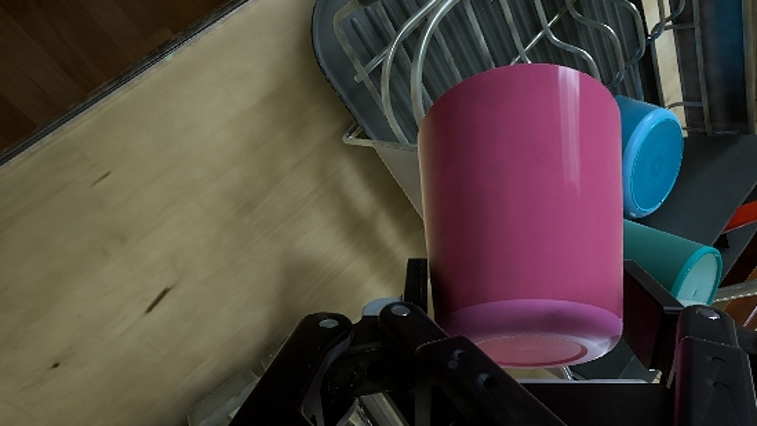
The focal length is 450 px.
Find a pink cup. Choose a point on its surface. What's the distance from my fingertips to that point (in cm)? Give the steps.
Where the fingertips would meet: at (513, 275), depth: about 16.9 cm
Pink cup: at (560, 153), depth: about 13.4 cm
Ahead = object depth - fingertip depth = 13.4 - 16.9 = -3.5 cm
Right of the fingertips: about 0.5 cm
Down from the fingertips: about -3.7 cm
Straight-line distance = sqrt(ahead^2 + right^2 + down^2) = sqrt((-3.5)^2 + 0.5^2 + (-3.7)^2) = 5.1 cm
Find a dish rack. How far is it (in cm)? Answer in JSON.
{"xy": [699, 10], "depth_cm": 40.0}
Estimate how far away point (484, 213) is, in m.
0.133
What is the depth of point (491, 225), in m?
0.131
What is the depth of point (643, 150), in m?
0.386
